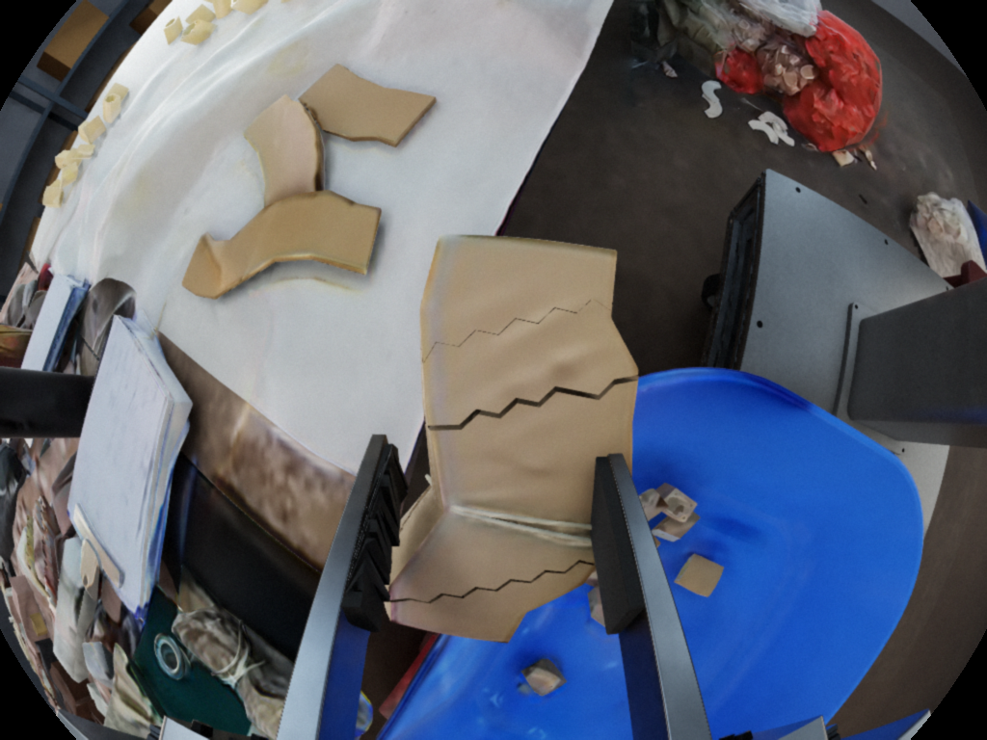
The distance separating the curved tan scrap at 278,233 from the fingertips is 7.1 in.
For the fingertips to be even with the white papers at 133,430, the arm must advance 2.1 in.
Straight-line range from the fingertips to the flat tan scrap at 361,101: 9.1 in.
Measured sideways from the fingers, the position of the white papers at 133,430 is 9.7 in left.
